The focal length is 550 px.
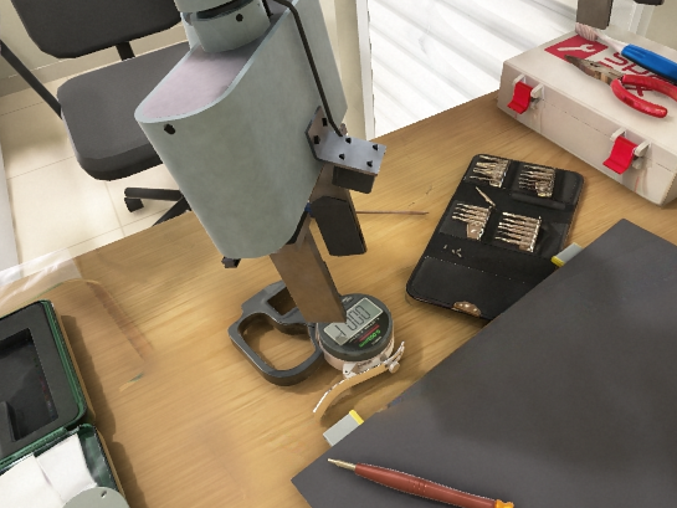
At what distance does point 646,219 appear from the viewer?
1.562ft

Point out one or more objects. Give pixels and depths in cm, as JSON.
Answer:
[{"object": "red precision screwdriver", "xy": [472, 504], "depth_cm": 30.6}, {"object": "dark grey digital thickness gauge", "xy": [355, 347], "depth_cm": 38.6}, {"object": "green open carrying case", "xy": [29, 399], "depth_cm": 40.5}, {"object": "black bit wallet", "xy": [519, 227], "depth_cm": 47.4}]

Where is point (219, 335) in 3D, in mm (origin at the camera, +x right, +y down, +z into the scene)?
(-94, 65, 436)

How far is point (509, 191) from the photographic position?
51.2 centimetres

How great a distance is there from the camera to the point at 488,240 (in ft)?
1.549

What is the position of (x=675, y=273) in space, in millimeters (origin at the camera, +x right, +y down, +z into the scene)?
(252, 15, 410)

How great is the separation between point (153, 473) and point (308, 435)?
0.104 meters

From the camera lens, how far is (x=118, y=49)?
1.547 m

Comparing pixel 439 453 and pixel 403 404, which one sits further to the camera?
pixel 403 404

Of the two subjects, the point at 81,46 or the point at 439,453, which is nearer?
the point at 439,453

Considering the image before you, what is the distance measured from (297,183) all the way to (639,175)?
13.82 inches

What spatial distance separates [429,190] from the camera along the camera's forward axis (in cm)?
52.9

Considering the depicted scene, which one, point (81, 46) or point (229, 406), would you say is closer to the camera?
point (229, 406)

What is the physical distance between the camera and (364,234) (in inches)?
19.58

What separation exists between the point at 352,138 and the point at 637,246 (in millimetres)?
261

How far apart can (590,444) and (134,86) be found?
1352 millimetres

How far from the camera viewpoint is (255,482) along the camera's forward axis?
354 mm

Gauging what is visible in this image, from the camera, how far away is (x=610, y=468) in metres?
0.320
